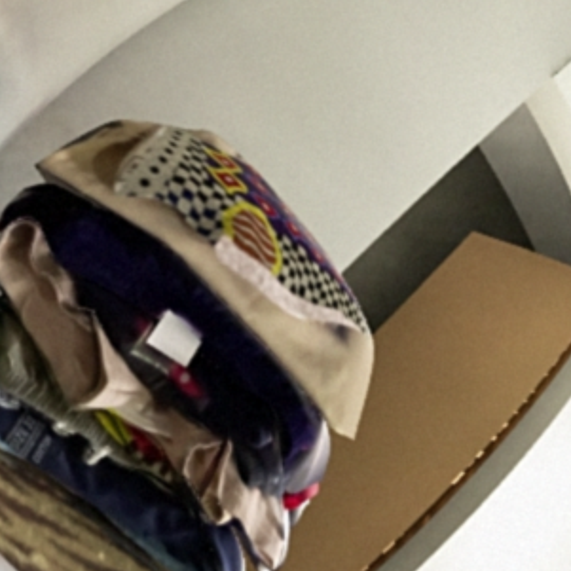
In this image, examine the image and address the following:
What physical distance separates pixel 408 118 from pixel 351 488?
974 millimetres

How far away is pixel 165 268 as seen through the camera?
0.816ft

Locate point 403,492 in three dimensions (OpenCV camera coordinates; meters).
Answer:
(0.332, 0.542, 1.048)

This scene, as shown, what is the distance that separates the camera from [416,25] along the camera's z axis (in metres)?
0.735

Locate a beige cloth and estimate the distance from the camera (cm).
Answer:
[202,215], 26.0 cm

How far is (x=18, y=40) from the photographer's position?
0.353 metres

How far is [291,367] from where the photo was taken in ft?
0.938

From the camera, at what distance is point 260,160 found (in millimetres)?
666

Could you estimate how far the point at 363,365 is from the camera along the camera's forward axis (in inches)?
12.12

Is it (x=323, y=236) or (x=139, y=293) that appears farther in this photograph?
(x=323, y=236)

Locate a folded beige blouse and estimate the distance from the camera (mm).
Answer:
(226,499), 244 mm

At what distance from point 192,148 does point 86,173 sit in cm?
7.2

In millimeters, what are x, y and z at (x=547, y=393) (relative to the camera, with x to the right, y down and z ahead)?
(740, 250, 1040)

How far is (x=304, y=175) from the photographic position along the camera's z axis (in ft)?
2.274

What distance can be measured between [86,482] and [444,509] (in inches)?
40.34

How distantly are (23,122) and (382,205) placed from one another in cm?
58.2

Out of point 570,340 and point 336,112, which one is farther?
point 570,340

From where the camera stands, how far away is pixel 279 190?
0.682 meters

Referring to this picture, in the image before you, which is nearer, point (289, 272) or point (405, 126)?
point (289, 272)
